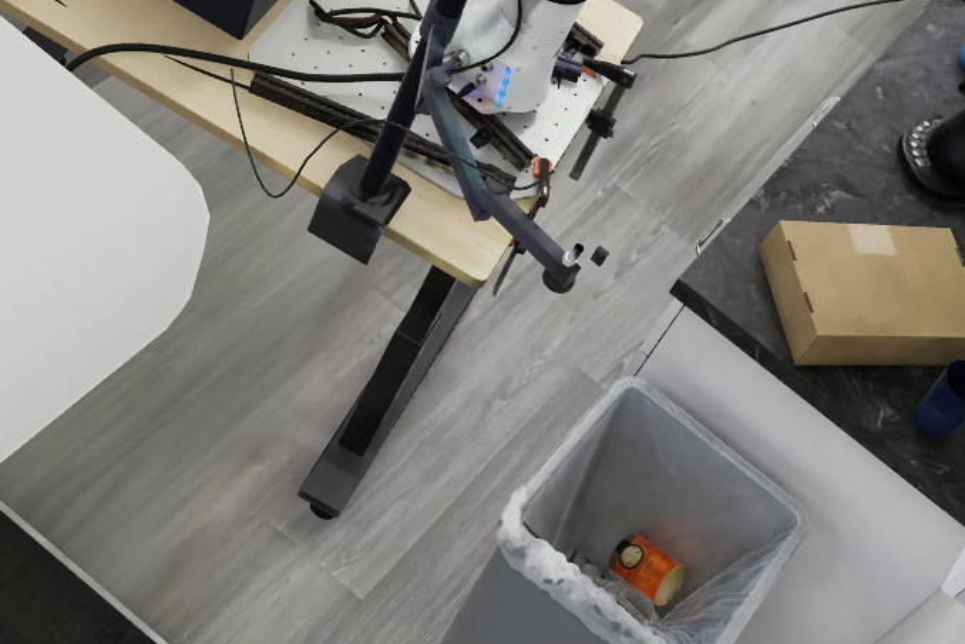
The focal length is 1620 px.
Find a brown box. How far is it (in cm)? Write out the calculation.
Pixel: (846, 307)
Endpoints: (876, 225), (876, 364)
Span in the image = 364 - 225 = 139 px
True span ≈ 22.8 cm
Depth = focal length × true span / span in the image = 1620 × 22.8 / 139 = 265.7 cm
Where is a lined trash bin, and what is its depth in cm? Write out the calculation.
Pixel: (695, 515)
Endpoints: (551, 452), (752, 613)
Span in the image = √((752 - 551)² + (613 - 452)²) = 258 px
True span ≈ 37.4 cm
Depth = focal length × true span / span in the image = 1620 × 37.4 / 258 = 234.8 cm
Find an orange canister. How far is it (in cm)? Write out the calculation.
Pixel: (654, 573)
Endpoints: (616, 547), (677, 590)
Span in the image = √((677 - 616)² + (590 - 547)²) = 75 px
True span ≈ 12.7 cm
Depth = focal length × true span / span in the image = 1620 × 12.7 / 75 = 274.3 cm
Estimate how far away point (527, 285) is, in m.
3.470
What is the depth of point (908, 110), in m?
2.886
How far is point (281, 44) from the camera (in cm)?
239.0
